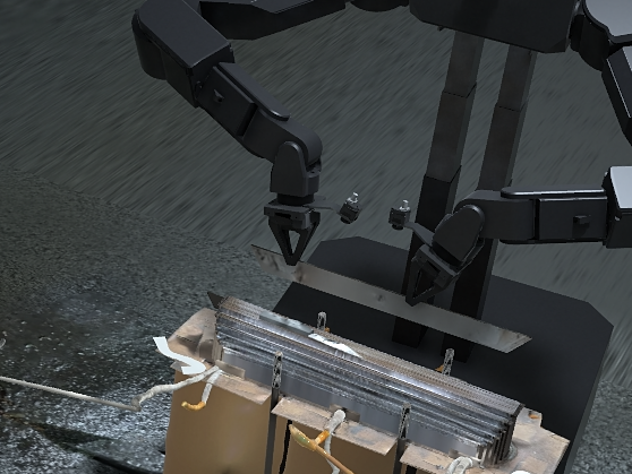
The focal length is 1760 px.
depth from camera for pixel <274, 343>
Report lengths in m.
About 2.63 meters.
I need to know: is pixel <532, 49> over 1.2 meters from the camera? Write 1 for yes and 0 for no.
1
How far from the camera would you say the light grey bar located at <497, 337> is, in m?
About 2.61 meters.
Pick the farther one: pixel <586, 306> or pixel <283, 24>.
Pixel <586, 306>.
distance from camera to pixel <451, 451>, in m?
About 2.54 meters.
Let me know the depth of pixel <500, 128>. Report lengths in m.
About 3.00 meters.
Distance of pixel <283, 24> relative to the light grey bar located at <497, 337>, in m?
About 0.62 meters.
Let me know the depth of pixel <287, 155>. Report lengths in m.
About 2.62 meters.
